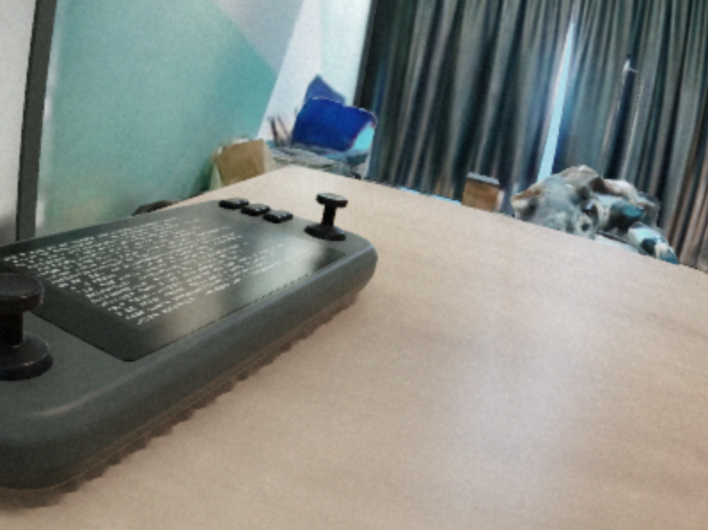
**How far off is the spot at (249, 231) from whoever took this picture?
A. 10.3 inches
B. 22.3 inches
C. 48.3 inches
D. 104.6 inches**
A. 10.3 inches

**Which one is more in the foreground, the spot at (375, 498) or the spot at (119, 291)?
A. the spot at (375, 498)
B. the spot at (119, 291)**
A. the spot at (375, 498)

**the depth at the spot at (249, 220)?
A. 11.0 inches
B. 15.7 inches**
A. 11.0 inches

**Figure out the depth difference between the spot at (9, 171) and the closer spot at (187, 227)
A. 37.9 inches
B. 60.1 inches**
A. 37.9 inches

